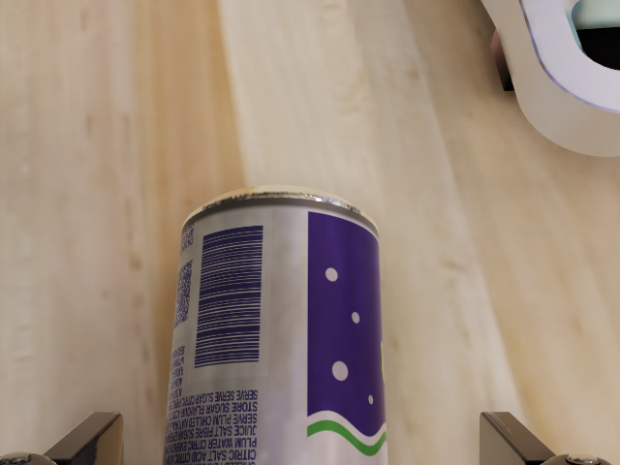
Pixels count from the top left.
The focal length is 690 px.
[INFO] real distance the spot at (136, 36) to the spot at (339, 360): 15.4 centimeters
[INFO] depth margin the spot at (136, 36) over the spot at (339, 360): 9.6 centimeters
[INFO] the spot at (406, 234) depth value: 21.8 centimeters
